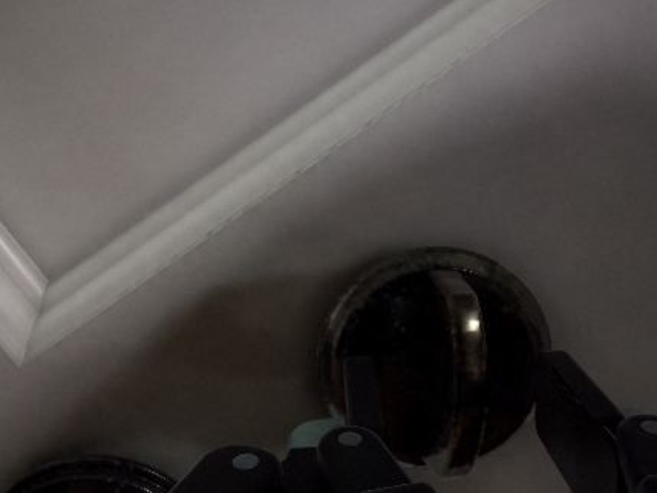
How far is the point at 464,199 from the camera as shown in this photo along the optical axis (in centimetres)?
17.9

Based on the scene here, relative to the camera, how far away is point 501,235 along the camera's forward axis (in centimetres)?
18.1

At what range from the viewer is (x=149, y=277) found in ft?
0.600

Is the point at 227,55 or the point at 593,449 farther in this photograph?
the point at 227,55

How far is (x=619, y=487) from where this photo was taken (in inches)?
4.83

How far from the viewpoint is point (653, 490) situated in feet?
0.325

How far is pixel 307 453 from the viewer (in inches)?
5.07

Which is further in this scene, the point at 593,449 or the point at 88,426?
the point at 88,426

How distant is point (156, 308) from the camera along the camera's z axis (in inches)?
7.27

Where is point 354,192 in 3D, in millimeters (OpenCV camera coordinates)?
(7, -14, 178)

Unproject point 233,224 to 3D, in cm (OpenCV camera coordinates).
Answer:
(-2.5, -0.6, 18.0)

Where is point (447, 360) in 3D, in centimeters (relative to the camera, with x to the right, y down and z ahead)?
(2.7, 2.6, 15.7)

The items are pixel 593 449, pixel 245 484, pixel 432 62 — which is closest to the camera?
pixel 245 484

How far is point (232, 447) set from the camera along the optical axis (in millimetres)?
121

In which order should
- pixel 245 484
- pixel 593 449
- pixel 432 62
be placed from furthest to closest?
1. pixel 432 62
2. pixel 593 449
3. pixel 245 484

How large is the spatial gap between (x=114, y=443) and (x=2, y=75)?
0.342 feet

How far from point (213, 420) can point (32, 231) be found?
2.88 inches

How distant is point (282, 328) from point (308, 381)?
0.055ft

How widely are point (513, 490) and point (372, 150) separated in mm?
105

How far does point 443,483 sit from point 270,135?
109 millimetres

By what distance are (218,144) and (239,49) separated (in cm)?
2.6

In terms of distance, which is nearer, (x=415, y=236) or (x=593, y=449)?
(x=593, y=449)

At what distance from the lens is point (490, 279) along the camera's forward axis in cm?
17.5
